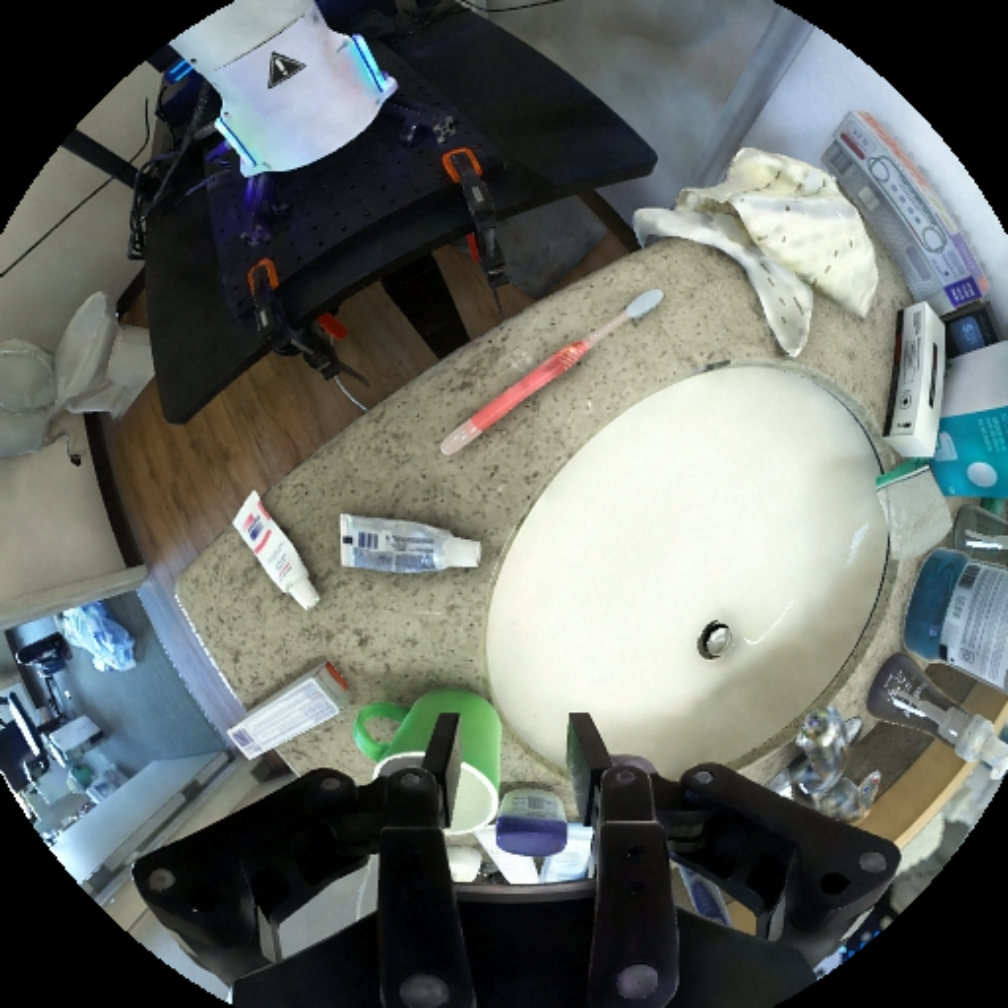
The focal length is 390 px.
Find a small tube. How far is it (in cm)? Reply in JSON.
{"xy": [412, 544], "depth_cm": 24.9}
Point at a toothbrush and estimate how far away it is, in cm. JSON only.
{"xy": [447, 447], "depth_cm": 24.8}
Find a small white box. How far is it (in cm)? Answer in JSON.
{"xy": [920, 424], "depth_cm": 19.4}
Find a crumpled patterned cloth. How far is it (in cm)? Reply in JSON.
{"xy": [776, 213], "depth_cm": 17.6}
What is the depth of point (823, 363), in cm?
23.7
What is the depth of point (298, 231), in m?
0.283
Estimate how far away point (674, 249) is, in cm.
23.9
